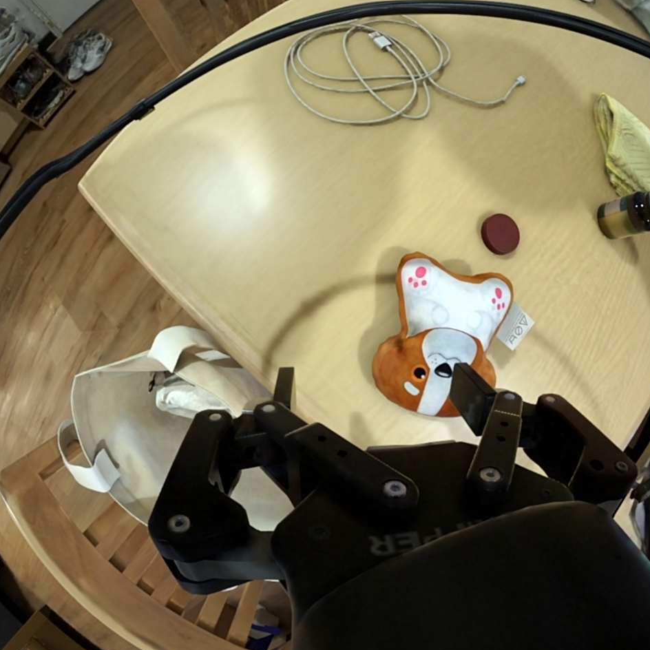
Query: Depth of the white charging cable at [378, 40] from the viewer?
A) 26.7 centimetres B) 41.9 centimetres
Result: A)
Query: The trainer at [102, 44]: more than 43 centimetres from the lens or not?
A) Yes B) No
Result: A)
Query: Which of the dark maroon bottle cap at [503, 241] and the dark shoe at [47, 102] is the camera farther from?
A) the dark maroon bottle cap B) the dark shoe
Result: B)
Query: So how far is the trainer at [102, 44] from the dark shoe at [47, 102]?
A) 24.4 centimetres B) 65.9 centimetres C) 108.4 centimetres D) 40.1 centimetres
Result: D)
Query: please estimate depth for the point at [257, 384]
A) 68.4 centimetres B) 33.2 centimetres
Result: B)
